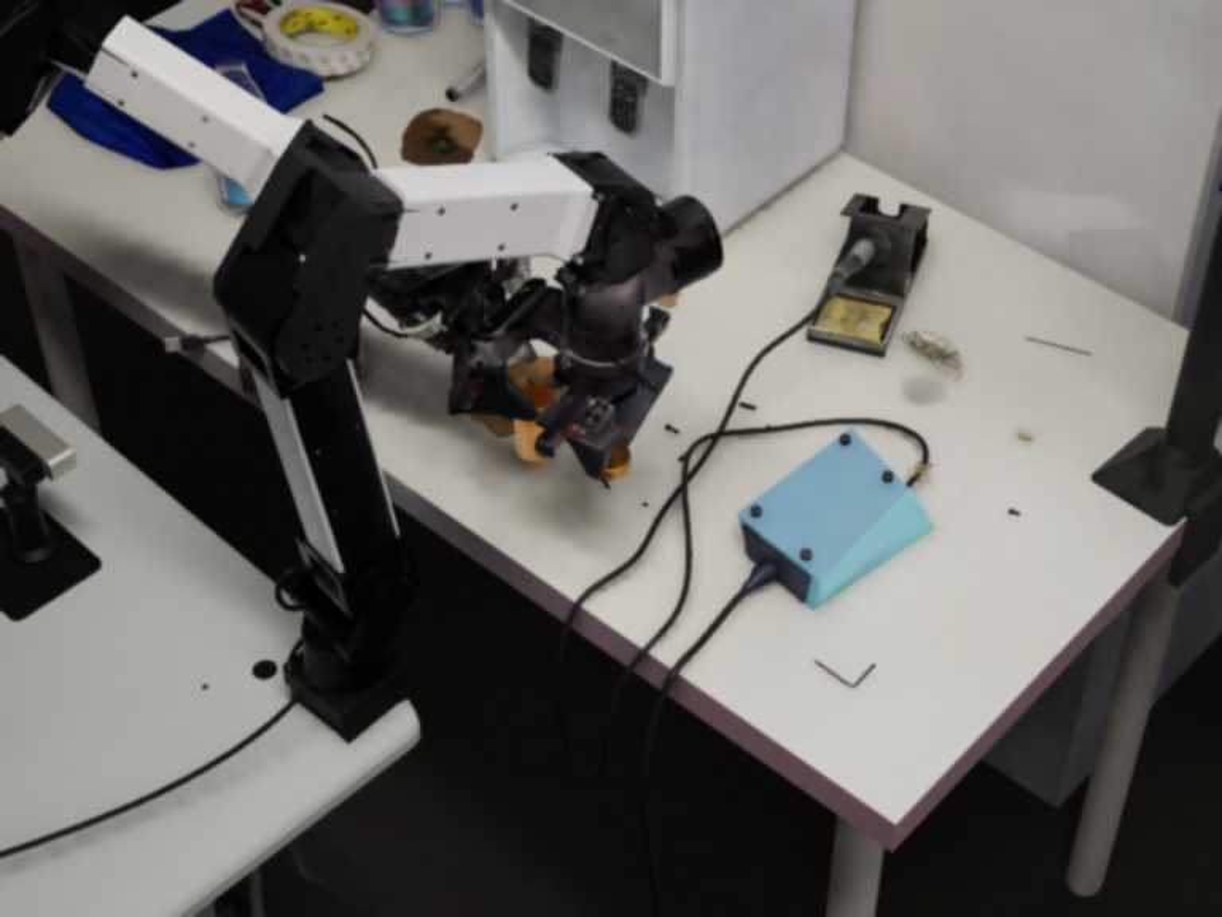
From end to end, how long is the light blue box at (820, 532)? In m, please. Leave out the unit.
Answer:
0.15
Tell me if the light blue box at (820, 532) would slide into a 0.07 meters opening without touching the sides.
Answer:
no
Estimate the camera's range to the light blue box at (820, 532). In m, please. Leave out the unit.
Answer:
1.69
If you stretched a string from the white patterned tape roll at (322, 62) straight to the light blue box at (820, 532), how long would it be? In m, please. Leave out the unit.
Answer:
0.80
